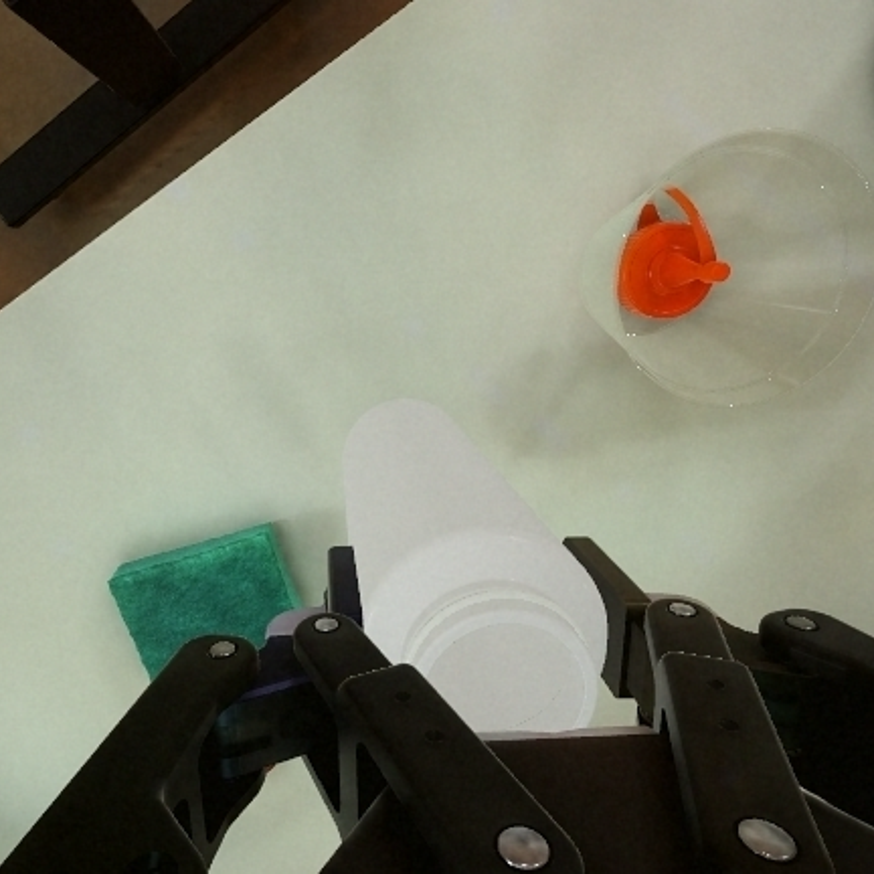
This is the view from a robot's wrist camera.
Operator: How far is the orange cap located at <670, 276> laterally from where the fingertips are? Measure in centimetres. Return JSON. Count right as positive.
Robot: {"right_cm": 11.2}
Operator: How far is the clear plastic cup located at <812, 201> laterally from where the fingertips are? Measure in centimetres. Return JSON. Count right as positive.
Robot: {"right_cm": 14.1}
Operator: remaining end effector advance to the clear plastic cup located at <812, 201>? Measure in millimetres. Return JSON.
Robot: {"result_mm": 87}
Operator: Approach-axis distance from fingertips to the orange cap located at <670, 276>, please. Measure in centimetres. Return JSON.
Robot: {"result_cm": 12.3}
